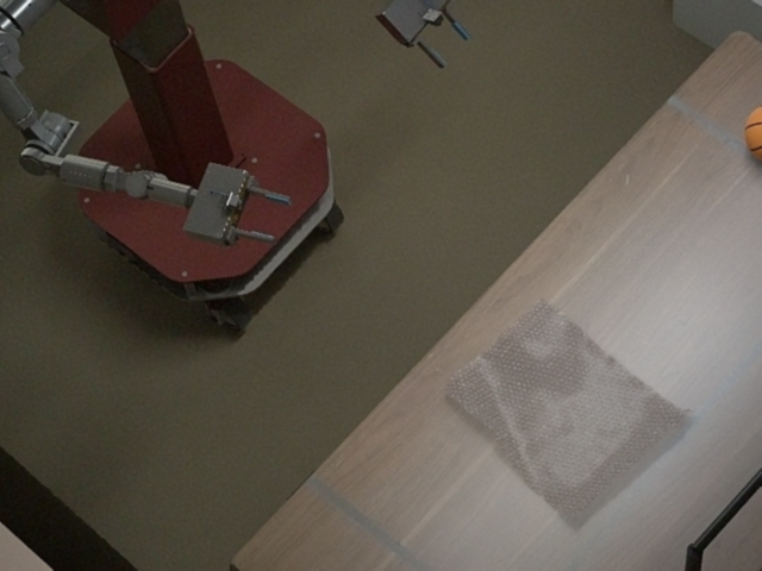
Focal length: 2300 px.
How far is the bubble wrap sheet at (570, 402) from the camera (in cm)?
444.3
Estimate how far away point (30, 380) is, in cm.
545.6
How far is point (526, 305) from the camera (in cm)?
442.1
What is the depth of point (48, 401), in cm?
542.4
